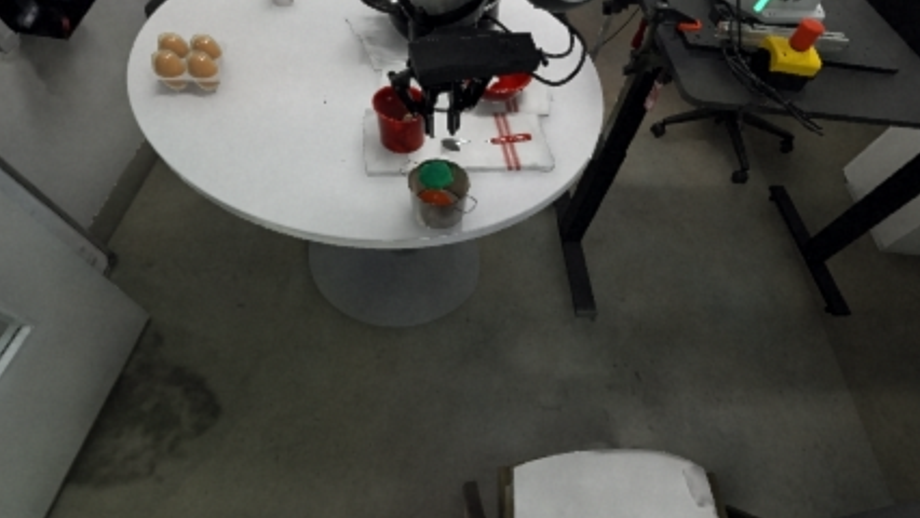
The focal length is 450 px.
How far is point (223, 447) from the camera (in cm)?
109.3
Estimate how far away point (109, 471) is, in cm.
102.7
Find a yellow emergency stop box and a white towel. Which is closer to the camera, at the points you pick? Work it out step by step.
Yellow emergency stop box: at (778, 72), depth ≈ 74.1 cm
White towel: at (385, 37), depth ≈ 94.6 cm
Compare the depths: 74.1 < 94.6
Closer to the camera: yellow emergency stop box
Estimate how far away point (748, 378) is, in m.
1.468
